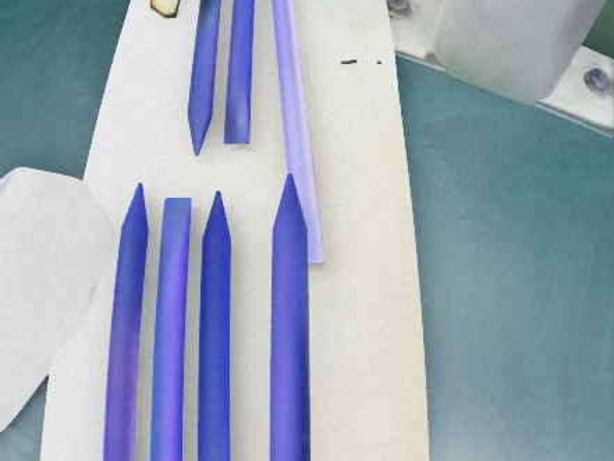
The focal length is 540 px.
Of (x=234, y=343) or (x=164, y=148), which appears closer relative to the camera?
(x=234, y=343)

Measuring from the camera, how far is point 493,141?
0.177 metres

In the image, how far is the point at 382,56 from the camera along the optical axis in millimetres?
184

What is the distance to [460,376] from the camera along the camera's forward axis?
144mm

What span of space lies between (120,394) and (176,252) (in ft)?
0.137

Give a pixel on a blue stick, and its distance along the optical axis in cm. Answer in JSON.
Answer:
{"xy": [123, 322], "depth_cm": 13.7}

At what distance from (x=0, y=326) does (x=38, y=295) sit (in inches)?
0.57

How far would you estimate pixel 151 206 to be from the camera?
0.160m

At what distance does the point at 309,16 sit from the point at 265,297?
111 millimetres

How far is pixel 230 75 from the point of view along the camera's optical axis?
0.568ft

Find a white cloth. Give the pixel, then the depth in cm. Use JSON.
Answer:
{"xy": [50, 238], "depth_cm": 14.7}

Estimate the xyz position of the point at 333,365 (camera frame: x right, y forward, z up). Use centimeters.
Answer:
(0.7, 14.2, -3.6)

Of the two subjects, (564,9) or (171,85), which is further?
(171,85)

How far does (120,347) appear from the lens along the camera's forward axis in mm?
134

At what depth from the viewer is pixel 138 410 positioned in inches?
5.32

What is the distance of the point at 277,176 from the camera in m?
0.166

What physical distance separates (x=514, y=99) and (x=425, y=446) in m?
0.124

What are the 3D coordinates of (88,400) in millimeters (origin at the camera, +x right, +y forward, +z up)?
(-60, 135, -47)
